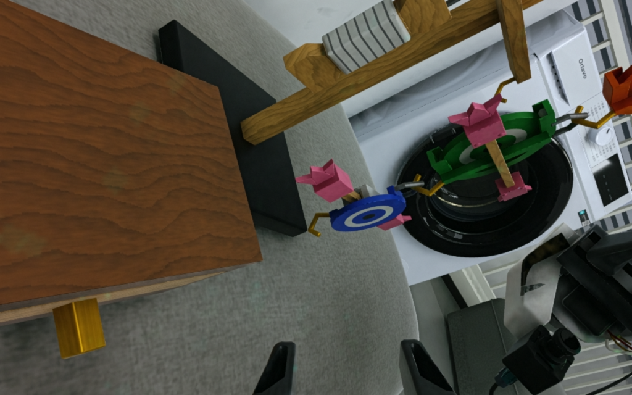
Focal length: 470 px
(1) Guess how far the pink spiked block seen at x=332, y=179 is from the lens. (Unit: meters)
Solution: ~0.235 m
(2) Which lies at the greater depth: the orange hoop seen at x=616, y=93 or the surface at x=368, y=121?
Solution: The surface at x=368, y=121
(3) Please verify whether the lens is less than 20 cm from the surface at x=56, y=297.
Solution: Yes
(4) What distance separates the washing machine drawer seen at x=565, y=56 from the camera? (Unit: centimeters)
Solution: ~112.9 cm
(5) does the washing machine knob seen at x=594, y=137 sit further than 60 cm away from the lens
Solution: Yes
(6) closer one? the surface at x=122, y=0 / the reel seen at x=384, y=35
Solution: The reel seen at x=384, y=35
